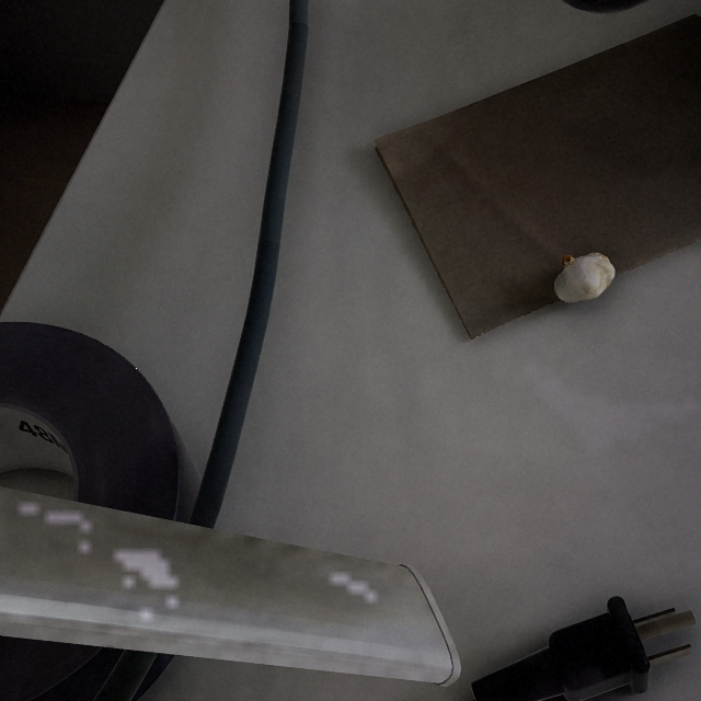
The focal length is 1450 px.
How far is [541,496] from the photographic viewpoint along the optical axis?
1.677 feet

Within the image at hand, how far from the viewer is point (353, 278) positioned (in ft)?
1.886

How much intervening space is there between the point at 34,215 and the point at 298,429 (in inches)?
45.09

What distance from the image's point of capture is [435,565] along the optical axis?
0.504 meters

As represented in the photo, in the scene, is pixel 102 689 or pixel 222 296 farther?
pixel 222 296

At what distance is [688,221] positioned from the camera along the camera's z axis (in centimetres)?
56.1

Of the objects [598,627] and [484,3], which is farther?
[484,3]

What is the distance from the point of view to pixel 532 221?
57.2 centimetres

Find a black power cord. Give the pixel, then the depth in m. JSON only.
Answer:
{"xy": [609, 661], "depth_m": 0.457}

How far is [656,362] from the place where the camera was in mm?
533

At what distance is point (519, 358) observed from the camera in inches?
21.38

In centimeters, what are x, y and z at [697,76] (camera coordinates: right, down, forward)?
(14.3, -11.3, 60.0)

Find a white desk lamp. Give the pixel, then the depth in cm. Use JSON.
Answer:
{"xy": [61, 585], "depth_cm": 27.1}

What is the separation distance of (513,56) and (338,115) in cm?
7.9

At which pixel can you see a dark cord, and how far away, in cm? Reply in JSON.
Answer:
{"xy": [256, 334], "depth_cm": 51.3}

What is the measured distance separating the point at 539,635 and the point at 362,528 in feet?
0.243

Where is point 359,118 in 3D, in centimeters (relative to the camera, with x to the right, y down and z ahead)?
(0.4, -9.9, 61.9)

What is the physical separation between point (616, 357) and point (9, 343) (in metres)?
0.222

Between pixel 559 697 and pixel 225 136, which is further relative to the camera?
pixel 225 136

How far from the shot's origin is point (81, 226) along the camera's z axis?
61.2 cm
